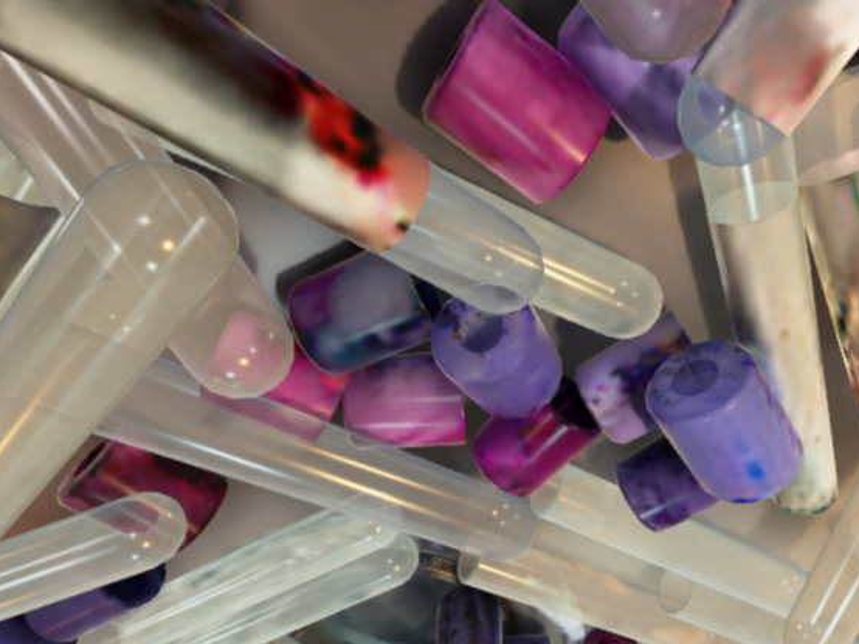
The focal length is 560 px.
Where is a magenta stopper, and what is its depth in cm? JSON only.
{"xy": [541, 98], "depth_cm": 6.4}
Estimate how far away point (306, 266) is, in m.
0.087
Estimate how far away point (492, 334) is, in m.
0.079
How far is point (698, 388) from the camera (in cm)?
7.8
